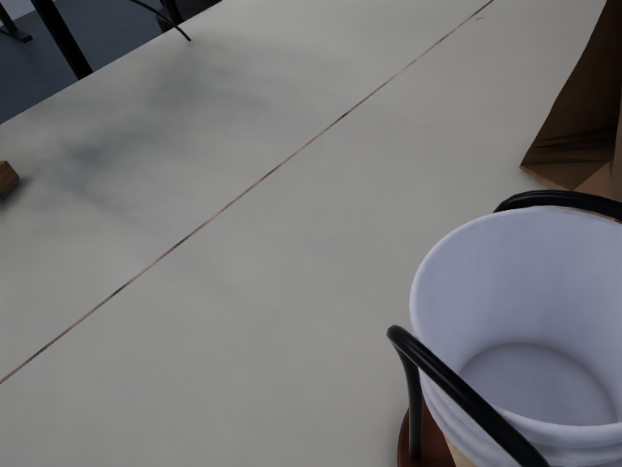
- pixel x=422, y=364 z-depth: 124 mm
- farther object (pixel x=259, y=207 | pixel x=446, y=2): pixel x=446, y=2
- pixel x=291, y=218 distance from viewpoint: 371 mm
- range offset pixel x=145, y=56 behind pixel x=531, y=249: 511 mm
- pixel x=612, y=67 range from camera: 277 mm
- distance from pixel x=531, y=249 to pixel x=446, y=2: 501 mm
